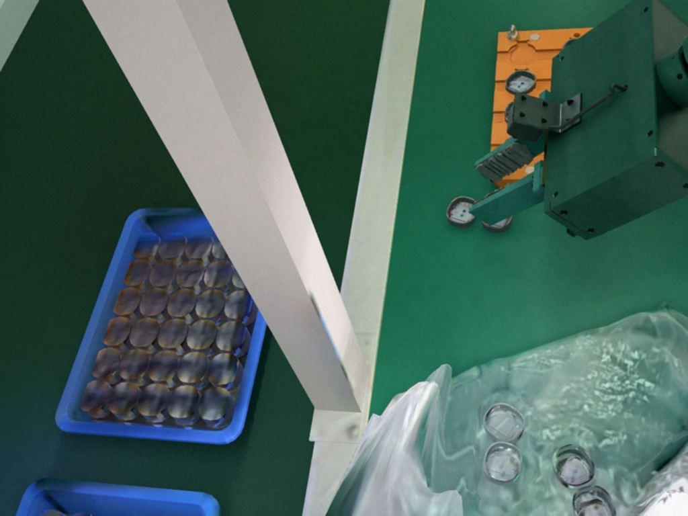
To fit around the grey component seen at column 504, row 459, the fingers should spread 2.6 centimeters.
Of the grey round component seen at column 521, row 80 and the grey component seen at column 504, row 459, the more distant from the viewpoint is the grey round component.
